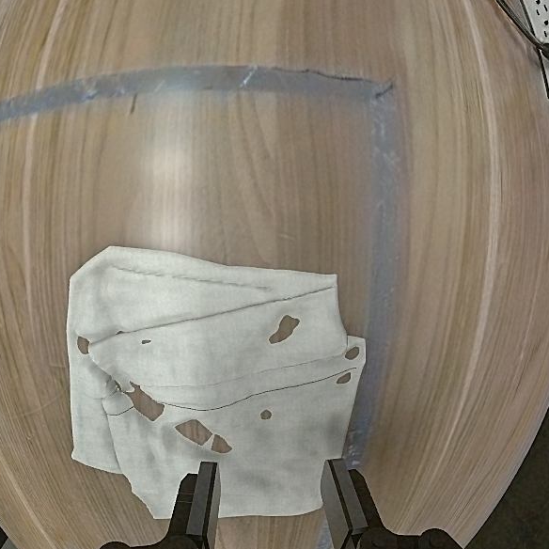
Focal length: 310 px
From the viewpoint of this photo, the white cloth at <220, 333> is 7.2 inches away.
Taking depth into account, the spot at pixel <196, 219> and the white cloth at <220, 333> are 2.8 inches apart.
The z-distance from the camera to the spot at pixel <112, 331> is 7.0 inches.
